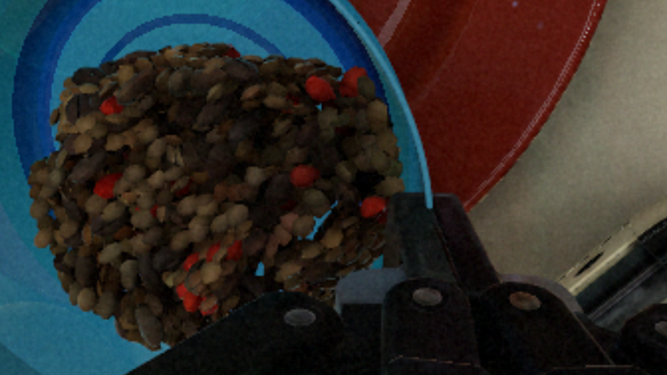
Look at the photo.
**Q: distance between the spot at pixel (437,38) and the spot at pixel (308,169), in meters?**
0.075 meters

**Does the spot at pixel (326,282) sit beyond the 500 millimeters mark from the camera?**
no

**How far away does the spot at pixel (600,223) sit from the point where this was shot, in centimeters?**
24.9 centimeters

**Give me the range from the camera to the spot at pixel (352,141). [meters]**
0.191 meters

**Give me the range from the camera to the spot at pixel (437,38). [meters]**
0.246 meters

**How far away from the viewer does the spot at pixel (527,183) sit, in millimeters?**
254 millimeters

